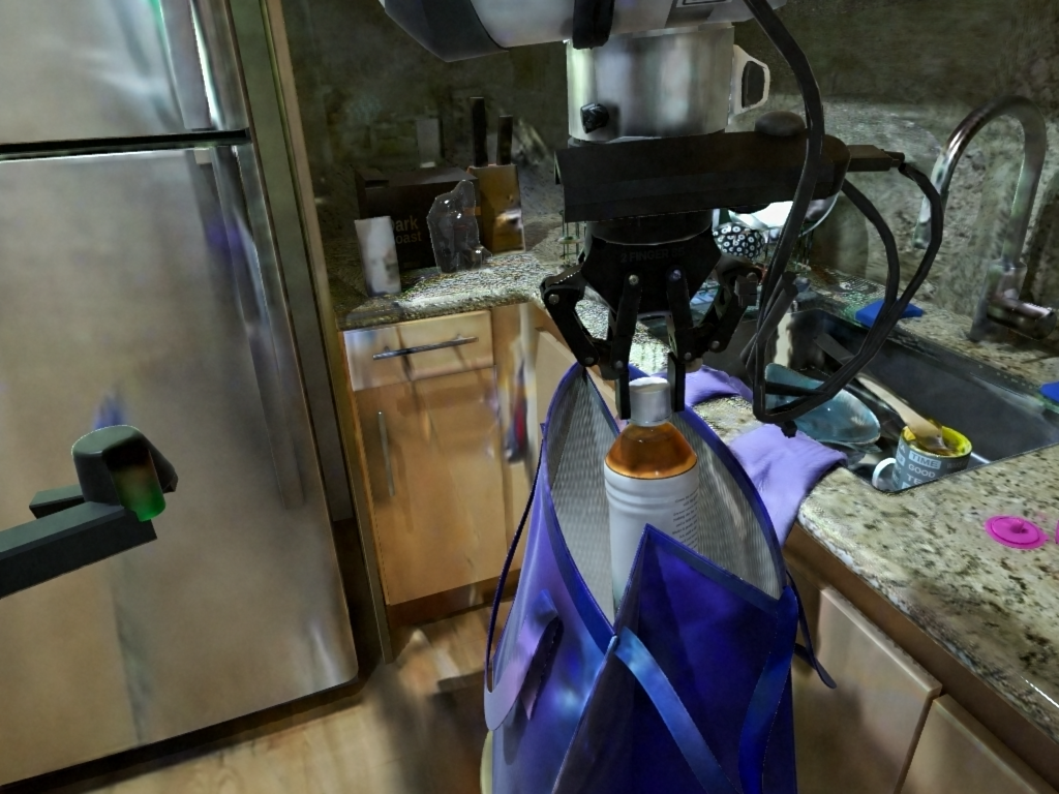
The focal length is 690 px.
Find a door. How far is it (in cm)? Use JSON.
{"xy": [453, 439], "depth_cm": 149.2}
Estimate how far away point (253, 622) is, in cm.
135.4
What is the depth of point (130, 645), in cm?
127.7
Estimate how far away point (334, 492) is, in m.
2.076
